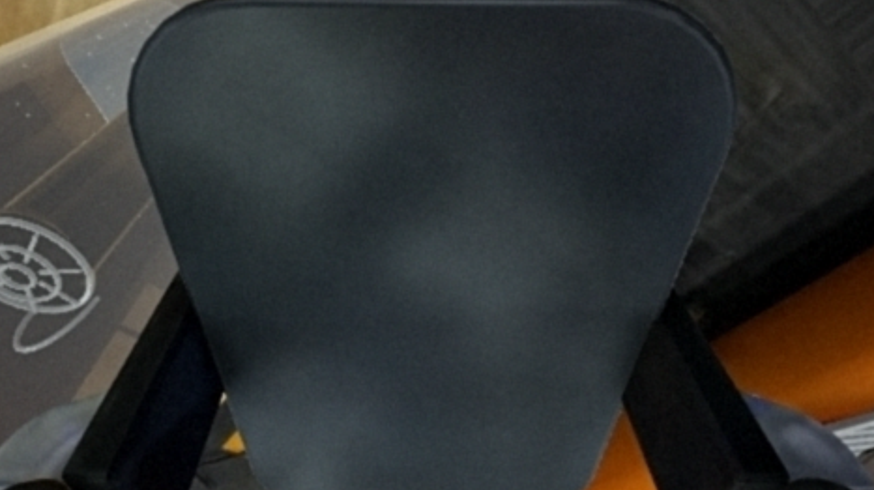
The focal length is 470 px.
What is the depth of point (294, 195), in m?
0.064
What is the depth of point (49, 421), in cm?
6.5
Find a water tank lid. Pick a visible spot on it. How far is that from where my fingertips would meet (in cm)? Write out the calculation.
Where the fingertips would meet: at (420, 271), depth: about 10.0 cm
Water tank lid: at (378, 318), depth: about 7.7 cm
Forward = object depth - fingertip depth = 7.7 - 10.0 = -2.3 cm
Right of the fingertips: about -0.7 cm
Down from the fingertips: about 0.4 cm
Total distance = sqrt(forward^2 + right^2 + down^2) = sqrt((-2.3)^2 + (-0.7)^2 + 0.4^2) = 2.4 cm
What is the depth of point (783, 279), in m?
1.453
